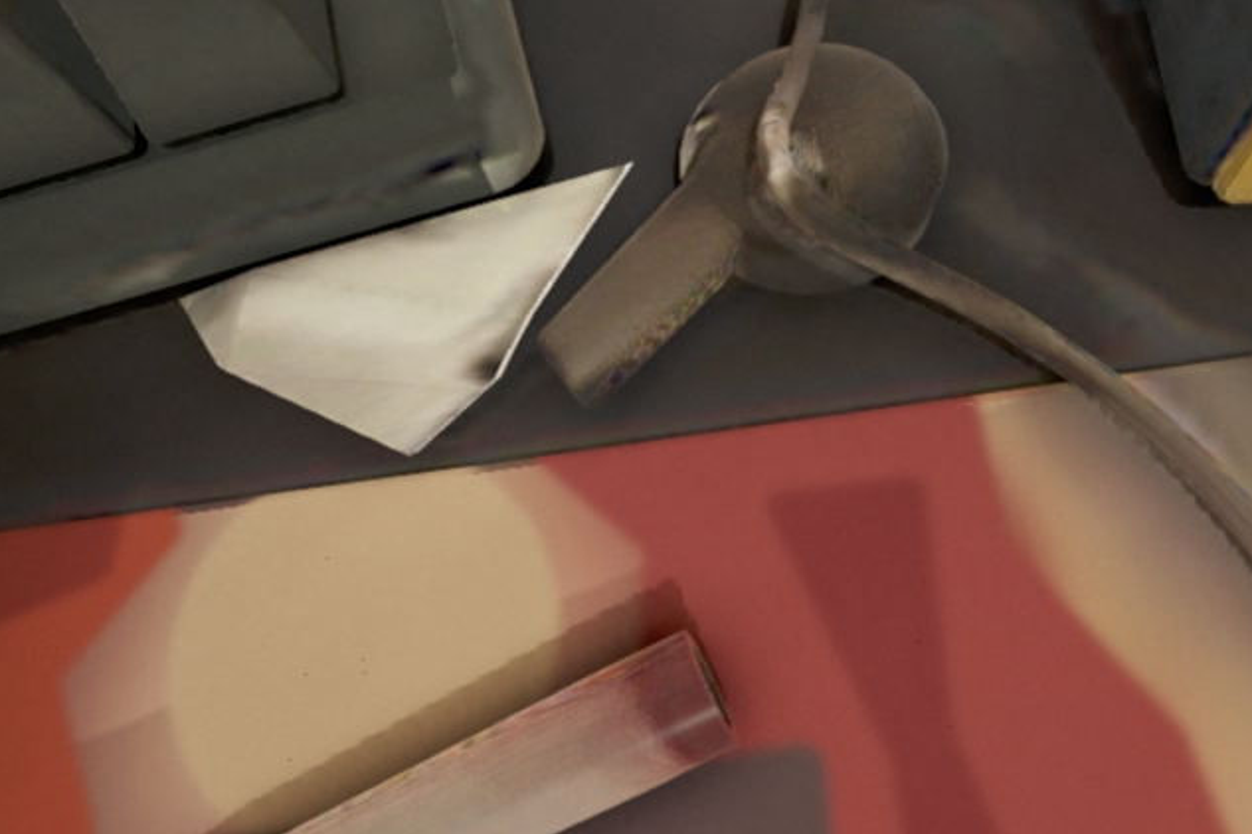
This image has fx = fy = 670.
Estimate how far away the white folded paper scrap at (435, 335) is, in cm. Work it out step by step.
Physical size ≈ 2.0 cm
Edges: (405, 227), (458, 414)
Size in pixels = √((458 - 405)² + (414 - 227)²) = 194 px
Depth = focal length · physical size / size in pixels = 670 · 2.0 / 194 = 6.9 cm
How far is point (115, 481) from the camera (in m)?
0.081
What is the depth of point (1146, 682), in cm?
6.3
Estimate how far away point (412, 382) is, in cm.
7.1
